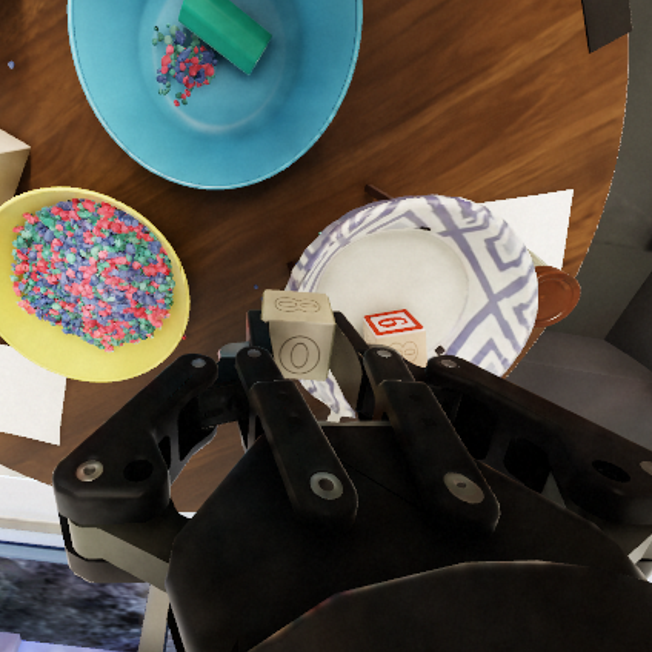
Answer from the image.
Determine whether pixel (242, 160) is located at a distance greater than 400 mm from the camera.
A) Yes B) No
B
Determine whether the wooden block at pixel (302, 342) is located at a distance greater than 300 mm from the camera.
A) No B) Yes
A
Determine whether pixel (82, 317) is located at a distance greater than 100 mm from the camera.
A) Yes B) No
A
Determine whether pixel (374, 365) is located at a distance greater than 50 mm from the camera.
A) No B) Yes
B
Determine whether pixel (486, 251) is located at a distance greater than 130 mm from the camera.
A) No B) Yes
B
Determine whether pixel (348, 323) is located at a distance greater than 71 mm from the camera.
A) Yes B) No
A
